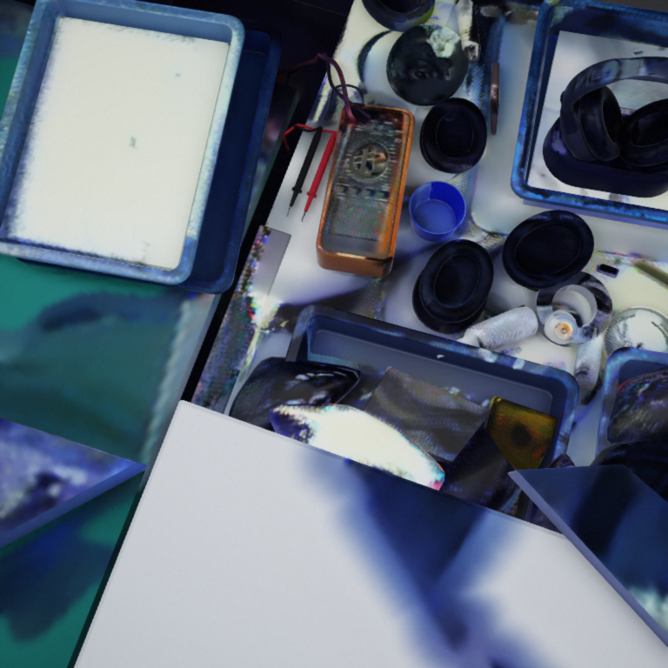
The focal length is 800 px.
Okay, the white cylinder at <509, 330> versus the flat rectangular panel at <610, 502>: which one's closer to the camera?
Answer:
Measured from the camera, the closer of the white cylinder at <509, 330> and the flat rectangular panel at <610, 502> is the flat rectangular panel.
Okay, point <611, 544> versus point <83, 250>: which one's closer to the camera?
Answer:
Measured from the camera, the closer of point <611, 544> and point <83, 250> is point <611, 544>.
Report the depth value at point <236, 158>. I need it in centimeters.
Answer:
The scene depth at point <236, 158> is 99.3 cm.
The black headphones at <638, 135> closer than 220 cm to the lens? Write 1 for yes and 0 for no.
Answer:
1
Is point <579, 75> farther from the camera than point <550, 40>, or is it the other way around?
Answer:
Between point <579, 75> and point <550, 40>, the greater distance from the camera belongs to point <550, 40>.
For the log: distance between the white cylinder at <509, 330> and the orange multimeter at <375, 168>, in centimeters?
Answer:
Straight-line distance, the white cylinder at <509, 330> to the orange multimeter at <375, 168>: 24.0 cm.
